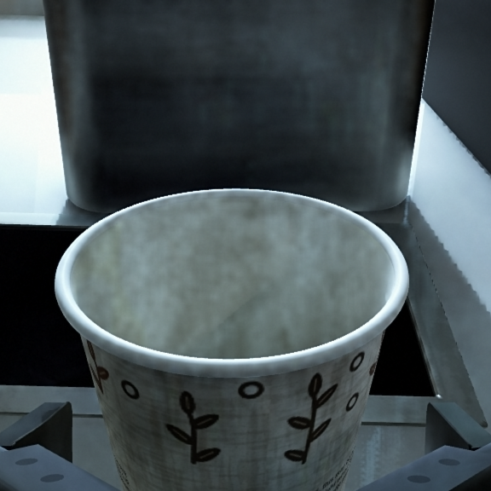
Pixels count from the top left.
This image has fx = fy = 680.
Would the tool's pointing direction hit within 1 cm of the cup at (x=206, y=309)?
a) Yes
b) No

b) No

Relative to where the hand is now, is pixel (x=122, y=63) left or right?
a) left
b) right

a) left

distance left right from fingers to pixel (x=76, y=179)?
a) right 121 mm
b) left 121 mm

b) left 121 mm

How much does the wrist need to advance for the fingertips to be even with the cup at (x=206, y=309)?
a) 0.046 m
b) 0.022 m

a) 0.046 m

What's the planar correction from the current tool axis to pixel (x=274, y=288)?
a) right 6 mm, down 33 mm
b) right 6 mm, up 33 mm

b) right 6 mm, up 33 mm

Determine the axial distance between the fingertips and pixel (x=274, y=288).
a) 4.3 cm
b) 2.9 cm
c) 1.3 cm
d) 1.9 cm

a) 4.3 cm

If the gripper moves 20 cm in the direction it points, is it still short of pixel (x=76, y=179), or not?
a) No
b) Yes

b) Yes

